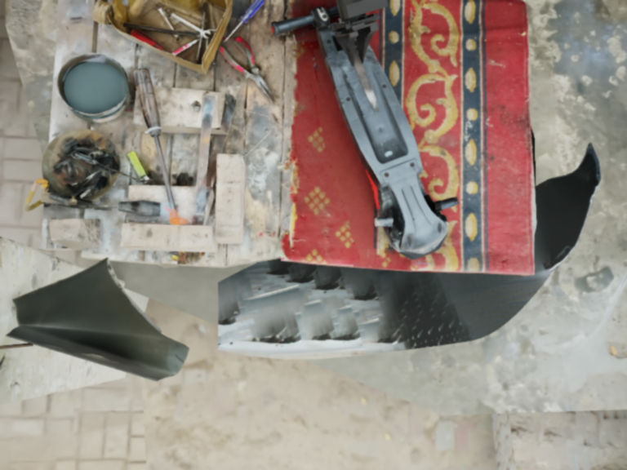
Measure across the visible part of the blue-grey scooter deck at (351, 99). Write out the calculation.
Actual span ~ 69.3 cm
Endpoints: (304, 16), (437, 249)
Apparent span = sqrt((437 - 304)**2 + (249 - 16)**2) = 268 px
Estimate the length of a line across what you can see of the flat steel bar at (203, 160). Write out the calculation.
Actual span ~ 29.2 cm
Endpoints: (198, 215), (210, 95)
Apparent span = sqrt((210 - 198)**2 + (215 - 95)**2) = 121 px
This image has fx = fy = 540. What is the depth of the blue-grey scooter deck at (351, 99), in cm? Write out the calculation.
Distance = focal length * actual span / apparent span = 540 * 69.3 / 268 = 139.6 cm
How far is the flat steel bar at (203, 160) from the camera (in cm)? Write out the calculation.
Distance = focal length * actual span / apparent span = 540 * 29.2 / 121 = 130.3 cm
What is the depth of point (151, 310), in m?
2.461
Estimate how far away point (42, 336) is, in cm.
97.6
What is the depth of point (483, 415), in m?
2.583
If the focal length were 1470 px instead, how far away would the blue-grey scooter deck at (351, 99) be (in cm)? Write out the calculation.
Distance = focal length * actual span / apparent span = 1470 * 69.3 / 268 = 380.1 cm
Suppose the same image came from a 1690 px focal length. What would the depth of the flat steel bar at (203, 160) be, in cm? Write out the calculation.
Distance = focal length * actual span / apparent span = 1690 * 29.2 / 121 = 407.8 cm
